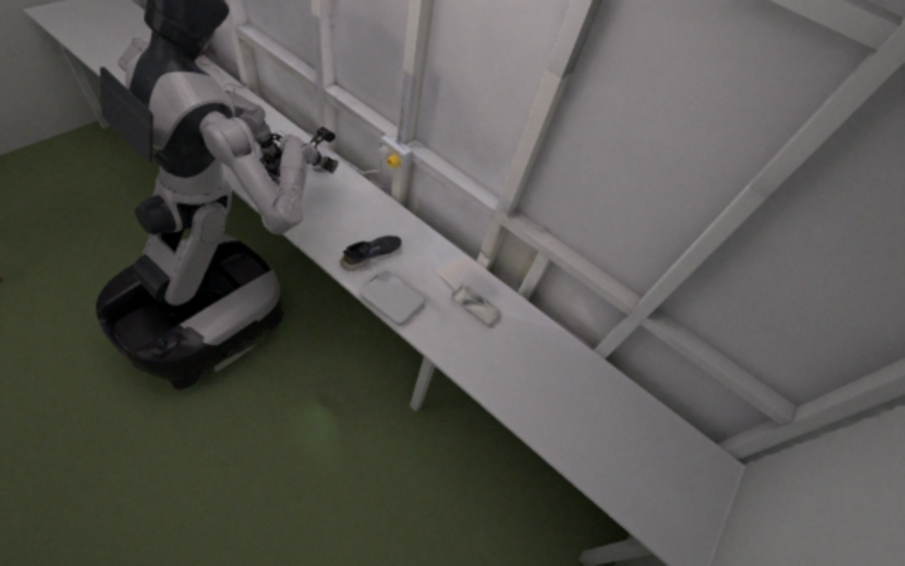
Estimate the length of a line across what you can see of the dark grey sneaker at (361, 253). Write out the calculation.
Real size ≈ 27.5 cm
Edge pixels: (339, 263), (399, 239)
Size in the image = √((399 − 339)² + (263 − 239)²) = 65 px
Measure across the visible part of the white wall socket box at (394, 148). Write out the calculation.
Real size ≈ 16.3 cm
Edge pixels: (381, 137), (411, 163)
Size in the image = √((411 − 381)² + (163 − 137)²) = 40 px
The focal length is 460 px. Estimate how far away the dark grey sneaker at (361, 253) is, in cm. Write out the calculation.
Distance = focal length × real size ÷ size in the image = 460 × 27.5 ÷ 65 = 194.6 cm
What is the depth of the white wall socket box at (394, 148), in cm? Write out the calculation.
Distance = focal length × real size ÷ size in the image = 460 × 16.3 ÷ 40 = 187.4 cm
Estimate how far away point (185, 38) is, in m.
1.343
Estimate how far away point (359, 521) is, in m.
2.016
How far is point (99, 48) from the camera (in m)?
2.407
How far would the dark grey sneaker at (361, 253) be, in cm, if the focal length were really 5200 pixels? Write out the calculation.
Distance = focal length × real size ÷ size in the image = 5200 × 27.5 ÷ 65 = 2200.0 cm
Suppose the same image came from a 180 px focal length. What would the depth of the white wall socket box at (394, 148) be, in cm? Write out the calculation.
Distance = focal length × real size ÷ size in the image = 180 × 16.3 ÷ 40 = 73.3 cm
